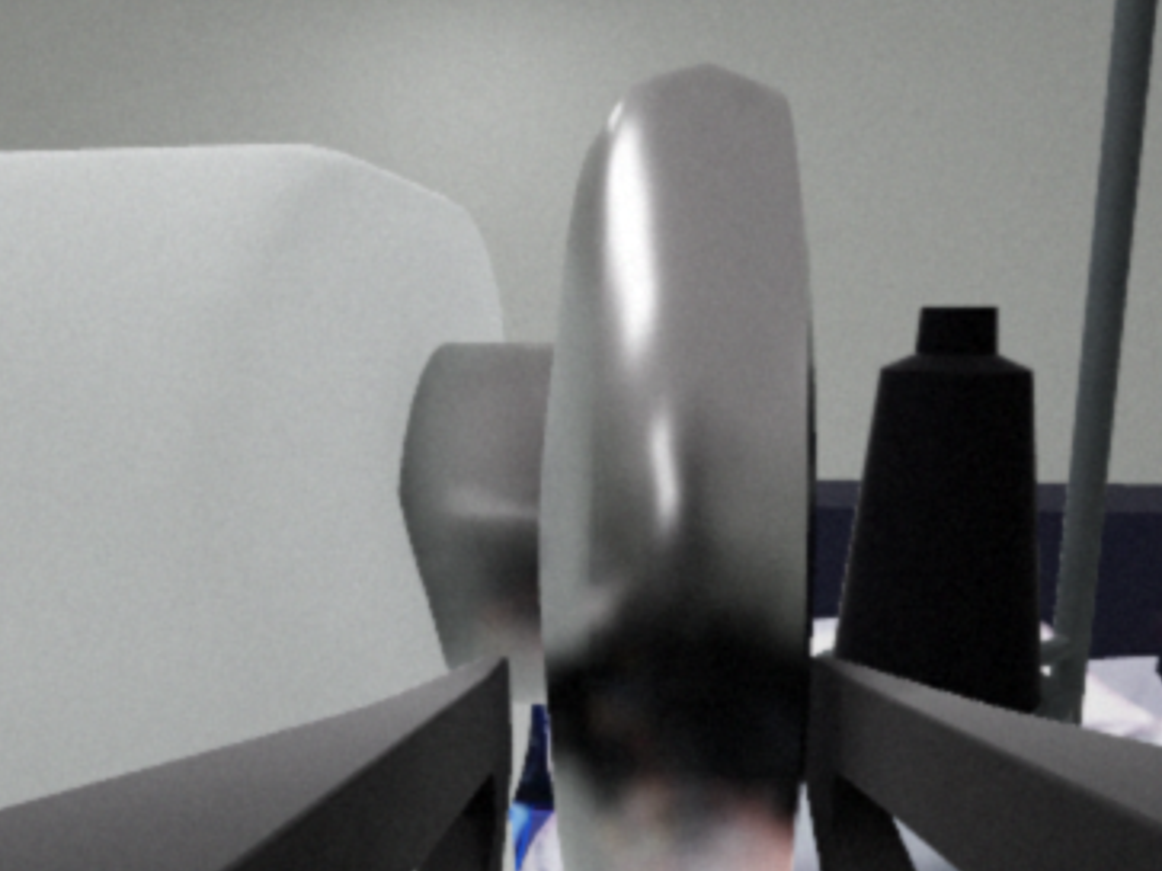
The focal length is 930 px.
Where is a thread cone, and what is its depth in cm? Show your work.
Location: (949, 533)
Endpoints: (855, 510), (1036, 510)
Apparent span = 1036 - 855 = 181 px
Physical span ≈ 5.6 cm
Depth = focal length * physical span / apparent span = 930 * 5.6 / 181 = 28.8 cm
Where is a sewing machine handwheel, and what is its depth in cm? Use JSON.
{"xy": [629, 597], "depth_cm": 8.8}
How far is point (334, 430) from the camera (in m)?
0.113
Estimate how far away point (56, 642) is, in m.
0.095
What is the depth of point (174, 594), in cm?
9.5
